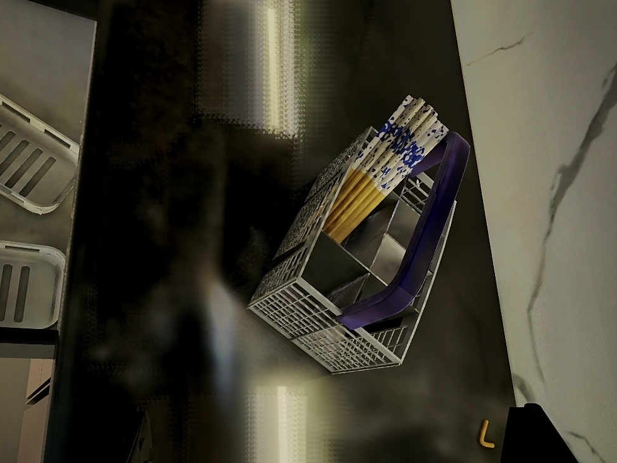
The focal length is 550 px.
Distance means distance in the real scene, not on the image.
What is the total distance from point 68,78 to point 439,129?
56.0cm

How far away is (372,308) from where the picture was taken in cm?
47.7

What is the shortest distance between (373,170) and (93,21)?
1.850 feet

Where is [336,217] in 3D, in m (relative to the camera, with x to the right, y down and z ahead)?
(0.030, -0.015, 0.597)

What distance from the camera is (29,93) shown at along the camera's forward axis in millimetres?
777

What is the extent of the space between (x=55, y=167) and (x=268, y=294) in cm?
39.5

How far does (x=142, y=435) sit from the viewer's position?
12.2 cm

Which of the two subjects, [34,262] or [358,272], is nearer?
[358,272]

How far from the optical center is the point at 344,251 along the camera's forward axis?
0.539 meters

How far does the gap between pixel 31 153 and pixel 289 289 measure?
0.406 meters

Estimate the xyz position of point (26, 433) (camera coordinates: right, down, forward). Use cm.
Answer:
(-51.6, 37.1, 101.7)

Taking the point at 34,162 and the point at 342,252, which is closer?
the point at 342,252

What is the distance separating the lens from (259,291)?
59.8cm

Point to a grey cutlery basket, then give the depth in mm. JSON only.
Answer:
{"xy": [394, 256], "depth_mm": 593}

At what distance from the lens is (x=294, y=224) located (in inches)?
26.02

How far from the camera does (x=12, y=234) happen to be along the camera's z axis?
0.707 metres

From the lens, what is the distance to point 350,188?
0.582 metres

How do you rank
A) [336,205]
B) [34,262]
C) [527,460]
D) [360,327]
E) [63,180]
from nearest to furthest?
[527,460] → [360,327] → [336,205] → [34,262] → [63,180]

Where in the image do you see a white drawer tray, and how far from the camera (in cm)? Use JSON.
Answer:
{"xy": [58, 189], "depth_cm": 74.9}
